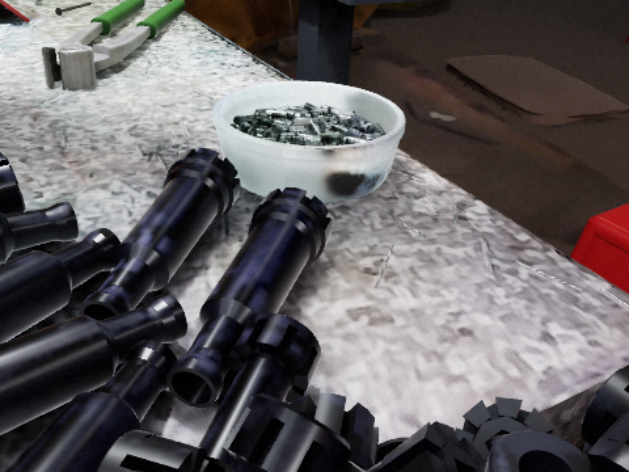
Input: Estimate the distance between the camera and the green handled pliers near 81,66. Tell me briefly.
Output: Looks like 33.1 cm.
Input: Estimate the distance between the camera and point 20,468. Tell me briefly.
Output: Looks like 11.5 cm.
Input: What's the camera's distance to point 463,176? Tell me briefly.
Output: It's 203.8 cm away.
